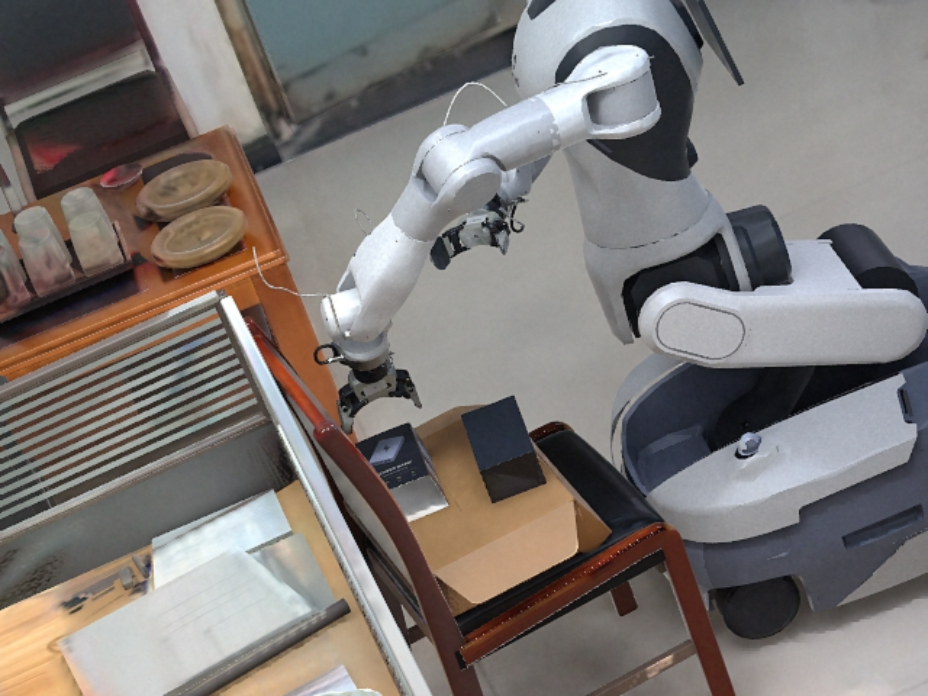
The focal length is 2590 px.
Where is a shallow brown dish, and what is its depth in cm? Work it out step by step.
Location: (199, 189)
Edge pixels: (138, 208), (230, 171)
Apparent size = √((230 - 138)² + (208 - 171)²) = 99 px
Real size ≈ 20.9 cm
Distance = focal length × real size / apparent size = 2590 × 20.9 / 99 = 546.8 cm
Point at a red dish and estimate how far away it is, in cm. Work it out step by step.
Location: (118, 181)
Edge pixels: (104, 186), (141, 168)
Apparent size = √((141 - 104)² + (186 - 168)²) = 41 px
Real size ≈ 9.4 cm
Distance = focal length × real size / apparent size = 2590 × 9.4 / 41 = 593.8 cm
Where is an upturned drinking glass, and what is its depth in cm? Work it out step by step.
Location: (93, 244)
Edge pixels: (82, 214), (105, 269)
Apparent size = √((105 - 82)² + (269 - 214)²) = 60 px
Real size ≈ 12.2 cm
Distance = focal length × real size / apparent size = 2590 × 12.2 / 60 = 526.6 cm
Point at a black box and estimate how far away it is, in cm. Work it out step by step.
Location: (505, 469)
Edge pixels: (475, 459), (530, 439)
Apparent size = √((530 - 475)² + (459 - 439)²) = 59 px
Real size ≈ 9.5 cm
Distance = focal length × real size / apparent size = 2590 × 9.5 / 59 = 417.0 cm
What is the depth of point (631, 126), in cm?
399.7
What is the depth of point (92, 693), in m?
3.696
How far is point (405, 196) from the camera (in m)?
3.967
